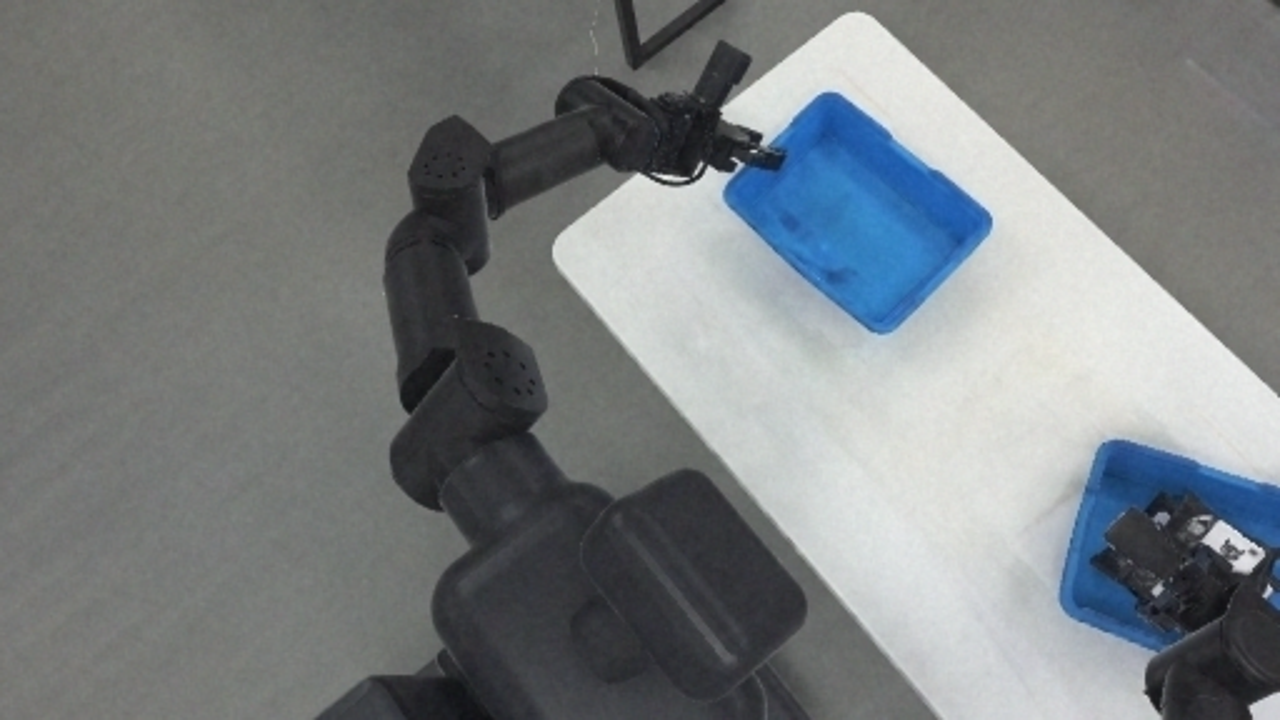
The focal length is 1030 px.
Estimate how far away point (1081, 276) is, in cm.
147.3
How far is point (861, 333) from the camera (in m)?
1.481
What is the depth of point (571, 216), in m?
2.402
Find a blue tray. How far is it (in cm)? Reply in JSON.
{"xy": [858, 196], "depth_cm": 153.8}
